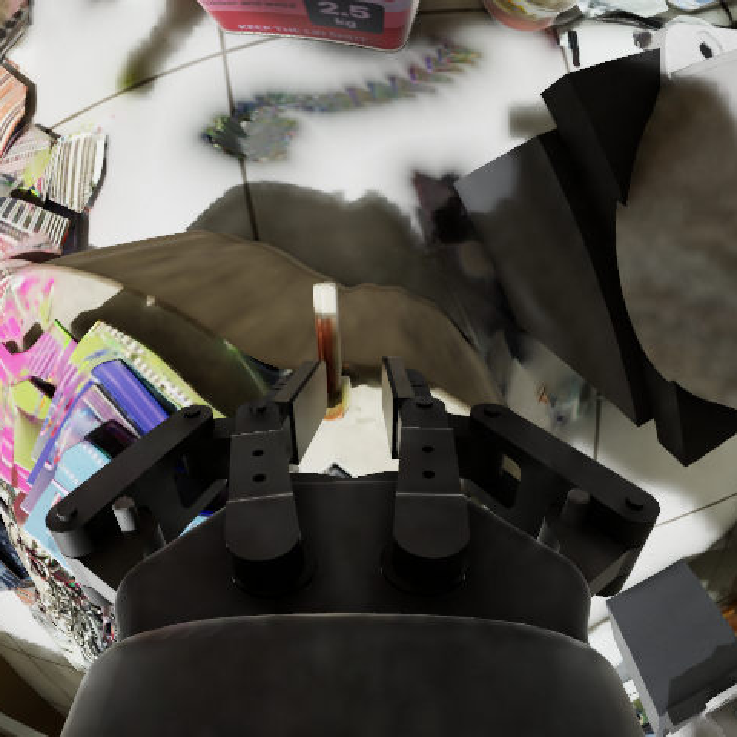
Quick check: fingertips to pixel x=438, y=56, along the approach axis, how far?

231 mm.

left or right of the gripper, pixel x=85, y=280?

Left.

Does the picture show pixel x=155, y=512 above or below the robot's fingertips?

Below.

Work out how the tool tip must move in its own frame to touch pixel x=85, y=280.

Left by 120 mm; up by 43 mm; forward by 25 mm.

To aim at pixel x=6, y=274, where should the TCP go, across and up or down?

Left by 319 mm; up by 39 mm.

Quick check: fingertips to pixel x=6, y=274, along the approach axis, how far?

164 mm.

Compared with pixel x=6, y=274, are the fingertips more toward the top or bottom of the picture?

Bottom.

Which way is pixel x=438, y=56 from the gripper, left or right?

Right.

